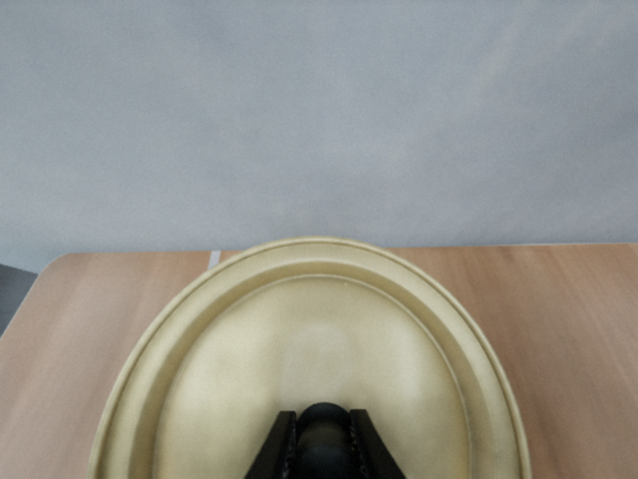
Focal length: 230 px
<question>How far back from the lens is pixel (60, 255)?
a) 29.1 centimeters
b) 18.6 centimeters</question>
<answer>a) 29.1 centimeters</answer>
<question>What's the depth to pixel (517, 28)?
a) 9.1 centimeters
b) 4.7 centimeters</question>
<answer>a) 9.1 centimeters</answer>
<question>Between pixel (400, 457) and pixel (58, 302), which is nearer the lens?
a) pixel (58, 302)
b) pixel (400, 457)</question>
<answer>b) pixel (400, 457)</answer>
